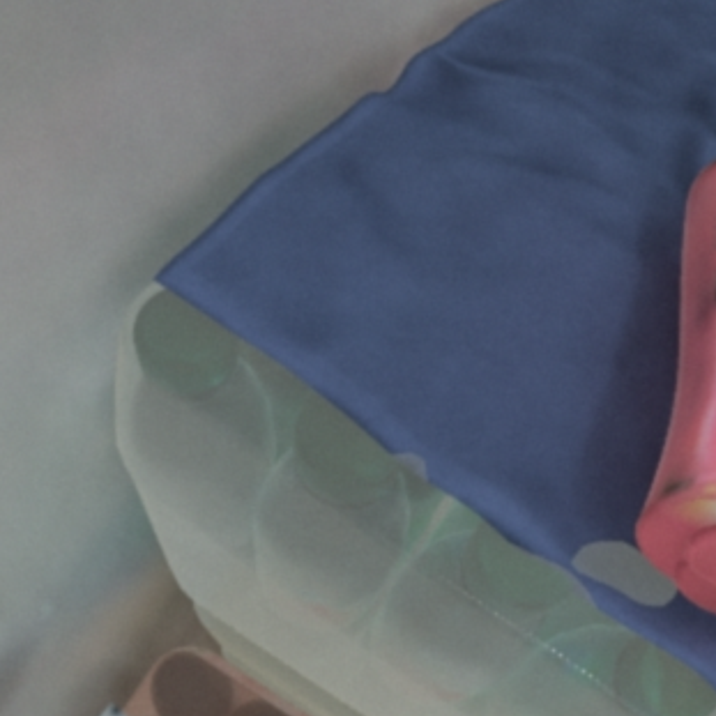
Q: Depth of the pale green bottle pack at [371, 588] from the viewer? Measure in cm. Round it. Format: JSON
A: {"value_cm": 19}
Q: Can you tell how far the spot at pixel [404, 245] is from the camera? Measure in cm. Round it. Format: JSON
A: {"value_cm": 22}
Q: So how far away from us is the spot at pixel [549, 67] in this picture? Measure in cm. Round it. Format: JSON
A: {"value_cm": 29}
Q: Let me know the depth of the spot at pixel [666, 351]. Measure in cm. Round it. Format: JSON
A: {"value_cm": 22}
